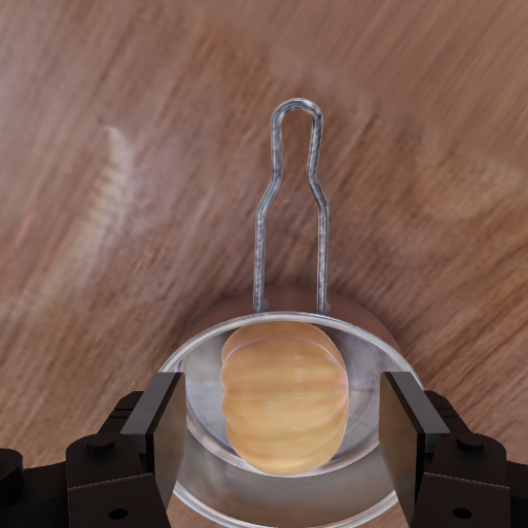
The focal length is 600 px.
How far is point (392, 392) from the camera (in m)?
0.14
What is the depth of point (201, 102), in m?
0.19
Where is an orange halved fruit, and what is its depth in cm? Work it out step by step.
Location: (280, 400)
Endpoints: (221, 398), (348, 398)
Size in the image = 348 − 221 = 127 px
True size ≈ 4.6 cm
Distance from the camera = focal length × true size ÷ size in the image = 600 × 4.6 ÷ 127 = 21.7 cm
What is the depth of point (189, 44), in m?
0.18
